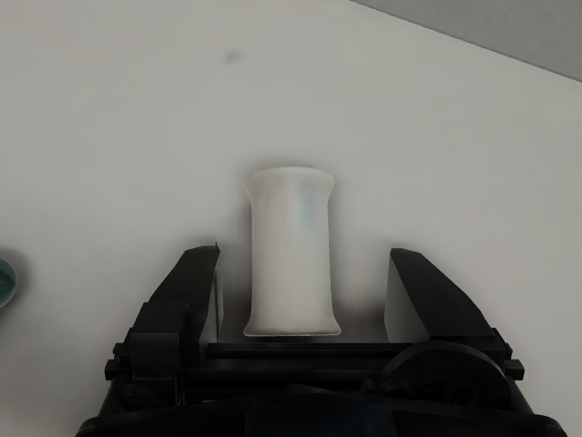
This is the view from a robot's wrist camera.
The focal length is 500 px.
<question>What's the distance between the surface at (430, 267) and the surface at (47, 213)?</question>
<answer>~132 millimetres</answer>
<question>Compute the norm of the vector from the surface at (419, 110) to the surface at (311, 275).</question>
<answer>The distance is about 84 millimetres.</answer>
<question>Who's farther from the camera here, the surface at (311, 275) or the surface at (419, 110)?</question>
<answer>The more distant is the surface at (419, 110).</answer>
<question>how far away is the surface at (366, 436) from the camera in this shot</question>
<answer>Around 96 millimetres.</answer>
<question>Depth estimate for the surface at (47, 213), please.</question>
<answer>Around 177 millimetres.</answer>
